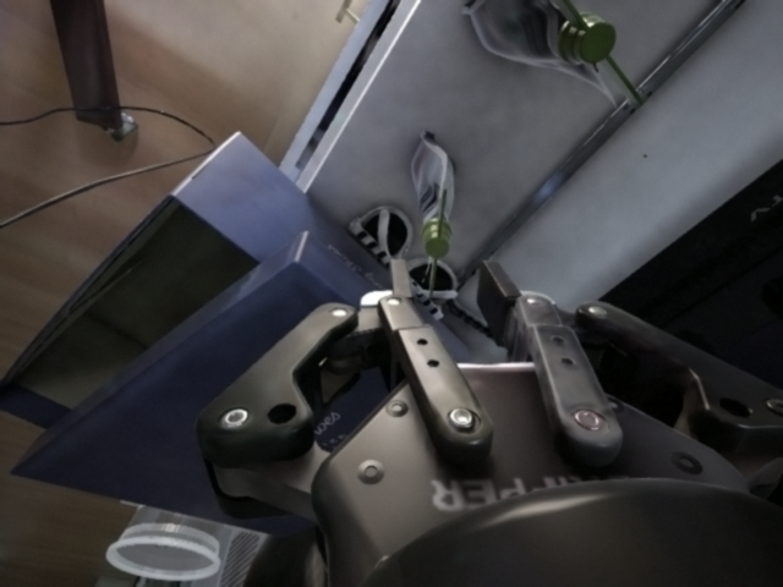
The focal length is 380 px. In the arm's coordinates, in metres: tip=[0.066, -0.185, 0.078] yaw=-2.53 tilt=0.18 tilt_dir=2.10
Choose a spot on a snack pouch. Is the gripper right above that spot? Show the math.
Snack pouch: pixel (436, 168)
Going straight down, the gripper lands at: (434, 243)
Offset right in the image ~ 0.004 m
Offset up in the image ~ 0.023 m
Image right, in the arm's axes = (cos(yaw), sin(yaw)) = (cos(-2.53), sin(-2.53)) = (-0.819, -0.574)
Image up, in the arm's axes = (-sin(yaw), cos(yaw)) = (0.574, -0.819)
Move = offset right * image right + offset up * image up = 0.004 * (-0.819, -0.574) + 0.023 * (0.574, -0.819) = (0.010, -0.021) m
Target = tip + move = (0.066, -0.185) + (0.010, -0.021) = (0.076, -0.206) m
Length of the move = sqrt(0.010**2 + (-0.021)**2) = 0.023 m
Lined up (within 0.02 m)? 0.023 >= 0.02, so no
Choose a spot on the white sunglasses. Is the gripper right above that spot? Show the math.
White sunglasses: pixel (392, 228)
Going straight down, the gripper lands at: (434, 243)
Offset right in the image ~ -0.020 m
Offset up in the image ~ -0.056 m (as if seen from straight overhead; perspective puts the point's pixel above the landing spot)
Image right, in the arm's axes = (cos(yaw), sin(yaw)) = (cos(-2.53), sin(-2.53)) = (-0.819, -0.574)
Image up, in the arm's axes = (-sin(yaw), cos(yaw)) = (0.574, -0.819)
Move = offset right * image right + offset up * image up = -0.020 * (-0.819, -0.574) + (-0.056) * (0.574, -0.819) = (-0.016, 0.057) m
Target = tip + move = (0.066, -0.185) + (-0.016, 0.057) = (0.050, -0.128) m
Length of the move = sqrt((-0.016)**2 + 0.057**2) = 0.059 m
Lined up (within 0.02 m)? 0.059 >= 0.02, so no
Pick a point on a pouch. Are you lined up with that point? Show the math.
Pouch: pixel (545, 45)
Going straight down, the gripper lands at: (434, 243)
Offset right in the image ~ 0.047 m
Offset up in the image ~ 0.084 m
Image right, in the arm's axes = (cos(yaw), sin(yaw)) = (cos(-2.53), sin(-2.53)) = (-0.819, -0.574)
Image up, in the arm's axes = (-sin(yaw), cos(yaw)) = (0.574, -0.819)
Move = offset right * image right + offset up * image up = 0.047 * (-0.819, -0.574) + 0.084 * (0.574, -0.819) = (0.010, -0.096) m
Target = tip + move = (0.066, -0.185) + (0.010, -0.096) = (0.076, -0.281) m
Length of the move = sqrt(0.010**2 + (-0.096)**2) = 0.097 m
Lined up (within 0.02 m)? 0.097 >= 0.02, so no
